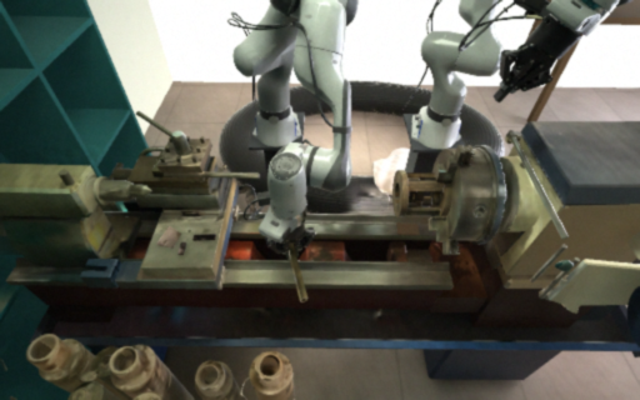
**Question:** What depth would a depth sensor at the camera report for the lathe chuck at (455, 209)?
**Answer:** 86.4 centimetres or so.

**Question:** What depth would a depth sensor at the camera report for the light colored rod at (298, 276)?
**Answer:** 98.4 centimetres or so.

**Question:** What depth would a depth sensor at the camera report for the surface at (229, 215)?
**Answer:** 113.5 centimetres or so.

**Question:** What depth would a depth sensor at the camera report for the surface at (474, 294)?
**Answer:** 114.2 centimetres or so.

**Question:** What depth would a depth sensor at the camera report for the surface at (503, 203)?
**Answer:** 82.2 centimetres or so.

